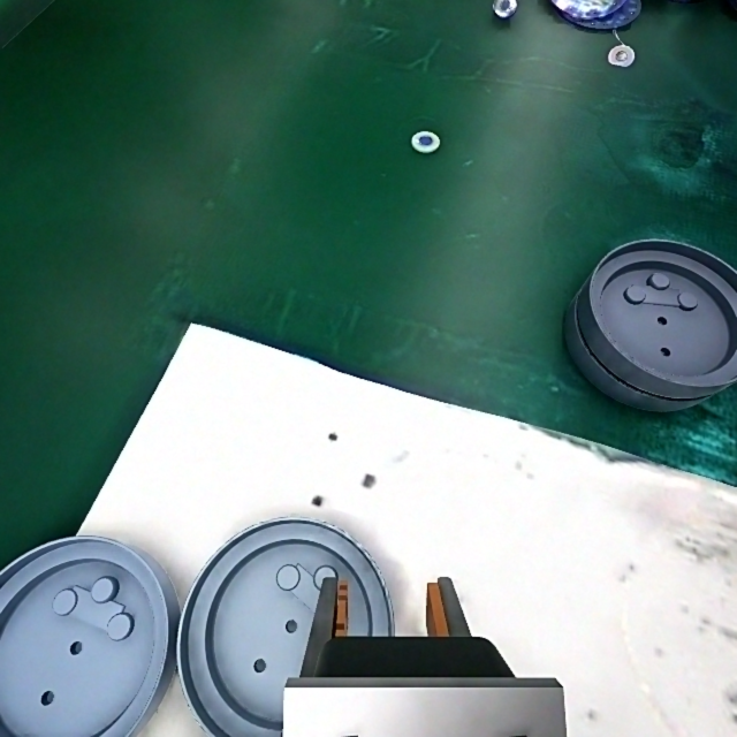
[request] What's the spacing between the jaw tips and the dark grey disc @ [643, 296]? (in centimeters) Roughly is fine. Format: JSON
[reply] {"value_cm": 15}
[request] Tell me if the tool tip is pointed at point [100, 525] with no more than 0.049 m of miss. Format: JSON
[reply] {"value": false}
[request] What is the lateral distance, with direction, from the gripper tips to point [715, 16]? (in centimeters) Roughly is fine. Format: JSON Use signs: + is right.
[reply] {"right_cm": 22}
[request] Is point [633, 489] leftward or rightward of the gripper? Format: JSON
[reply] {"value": "right"}
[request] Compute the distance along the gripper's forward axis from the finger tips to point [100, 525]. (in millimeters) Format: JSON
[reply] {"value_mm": 30}
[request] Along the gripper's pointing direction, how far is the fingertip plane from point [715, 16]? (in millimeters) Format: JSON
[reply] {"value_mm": 223}
